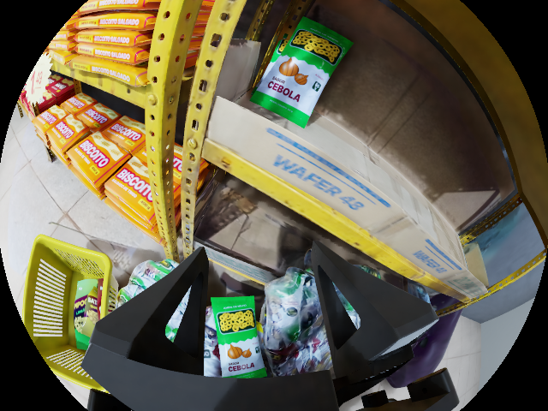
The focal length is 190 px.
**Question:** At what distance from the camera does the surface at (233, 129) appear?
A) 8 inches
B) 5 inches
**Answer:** A) 8 inches

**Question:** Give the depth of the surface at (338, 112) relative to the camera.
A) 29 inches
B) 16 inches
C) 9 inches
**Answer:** B) 16 inches

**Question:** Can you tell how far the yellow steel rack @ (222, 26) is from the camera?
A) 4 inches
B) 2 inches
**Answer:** A) 4 inches

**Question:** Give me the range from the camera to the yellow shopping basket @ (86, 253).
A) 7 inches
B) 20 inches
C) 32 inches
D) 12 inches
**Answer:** D) 12 inches

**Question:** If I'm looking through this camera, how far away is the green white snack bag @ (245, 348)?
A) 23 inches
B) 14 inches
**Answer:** B) 14 inches

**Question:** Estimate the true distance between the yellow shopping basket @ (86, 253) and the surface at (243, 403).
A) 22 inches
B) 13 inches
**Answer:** A) 22 inches

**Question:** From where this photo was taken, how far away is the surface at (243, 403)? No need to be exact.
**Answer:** 1 inch

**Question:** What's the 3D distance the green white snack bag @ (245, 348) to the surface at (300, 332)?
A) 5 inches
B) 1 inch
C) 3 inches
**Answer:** A) 5 inches

